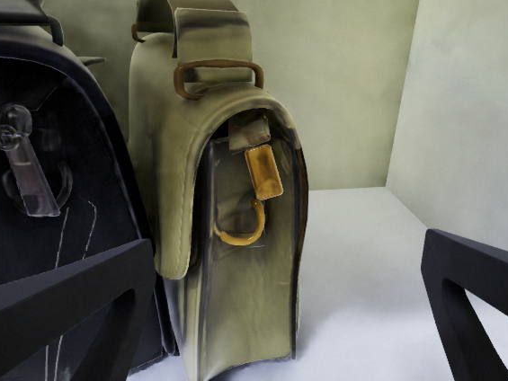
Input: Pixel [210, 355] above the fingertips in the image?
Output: Nope.
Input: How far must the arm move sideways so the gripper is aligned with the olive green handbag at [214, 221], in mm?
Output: 28 mm left.
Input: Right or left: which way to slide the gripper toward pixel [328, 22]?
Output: Right.
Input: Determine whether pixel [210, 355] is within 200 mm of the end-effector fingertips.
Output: Yep.
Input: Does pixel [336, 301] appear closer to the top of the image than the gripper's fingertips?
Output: Nope.
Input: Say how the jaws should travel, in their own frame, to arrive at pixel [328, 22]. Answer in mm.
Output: 35 mm right; 54 mm up; 271 mm forward.
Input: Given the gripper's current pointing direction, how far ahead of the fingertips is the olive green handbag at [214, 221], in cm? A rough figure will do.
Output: 4 cm.
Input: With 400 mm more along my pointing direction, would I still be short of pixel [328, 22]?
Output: Nope.
